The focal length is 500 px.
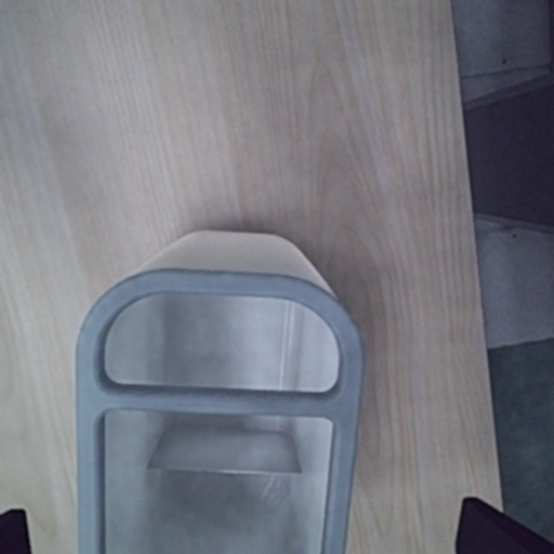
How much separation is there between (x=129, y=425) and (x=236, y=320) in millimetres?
78

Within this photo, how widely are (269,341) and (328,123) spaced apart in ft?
0.35

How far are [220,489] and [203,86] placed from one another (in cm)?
20.3

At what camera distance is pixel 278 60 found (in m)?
0.23

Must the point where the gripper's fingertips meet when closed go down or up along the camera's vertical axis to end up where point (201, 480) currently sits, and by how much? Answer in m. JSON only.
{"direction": "down", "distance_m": 0.055}

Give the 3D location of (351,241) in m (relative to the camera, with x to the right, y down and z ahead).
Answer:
(0.036, -0.017, 0.246)

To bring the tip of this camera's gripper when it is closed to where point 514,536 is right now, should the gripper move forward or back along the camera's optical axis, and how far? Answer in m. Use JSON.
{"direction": "back", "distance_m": 0.020}

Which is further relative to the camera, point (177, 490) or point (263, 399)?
point (177, 490)

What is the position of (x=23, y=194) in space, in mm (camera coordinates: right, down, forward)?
(-118, -38, 235)

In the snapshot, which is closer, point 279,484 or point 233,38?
point 233,38

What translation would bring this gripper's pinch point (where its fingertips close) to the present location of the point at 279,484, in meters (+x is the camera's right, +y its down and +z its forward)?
(0.008, 0.057, 0.161)

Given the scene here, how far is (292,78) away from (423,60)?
60 millimetres

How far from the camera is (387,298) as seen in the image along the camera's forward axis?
0.828 feet

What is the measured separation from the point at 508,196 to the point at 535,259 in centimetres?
24.1

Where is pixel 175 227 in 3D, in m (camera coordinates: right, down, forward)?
(-0.048, -0.023, 0.241)

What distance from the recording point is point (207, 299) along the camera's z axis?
24.6 centimetres

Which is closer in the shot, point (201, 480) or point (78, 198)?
point (78, 198)

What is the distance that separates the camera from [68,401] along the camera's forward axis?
0.841 feet

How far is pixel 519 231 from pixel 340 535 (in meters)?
0.58

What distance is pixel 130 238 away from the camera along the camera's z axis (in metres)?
0.24

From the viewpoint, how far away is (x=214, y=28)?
0.734ft

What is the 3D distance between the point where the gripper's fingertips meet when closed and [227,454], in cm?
13.6

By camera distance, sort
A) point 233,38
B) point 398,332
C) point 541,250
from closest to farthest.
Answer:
point 233,38 < point 398,332 < point 541,250

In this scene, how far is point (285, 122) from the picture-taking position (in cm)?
23.3

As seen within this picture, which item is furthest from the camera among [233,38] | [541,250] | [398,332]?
[541,250]

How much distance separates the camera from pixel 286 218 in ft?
0.79

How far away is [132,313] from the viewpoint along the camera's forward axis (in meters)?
0.18
